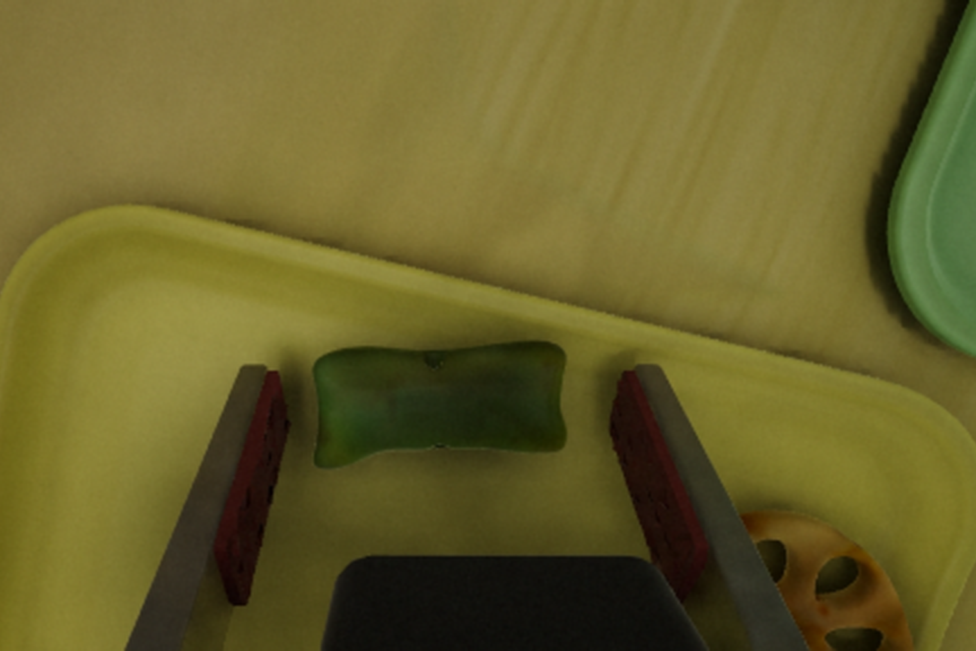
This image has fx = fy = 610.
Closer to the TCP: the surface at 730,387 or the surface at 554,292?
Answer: surface at 554,292
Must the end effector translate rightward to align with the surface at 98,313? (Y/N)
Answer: N
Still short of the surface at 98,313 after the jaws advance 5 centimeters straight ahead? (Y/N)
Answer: N
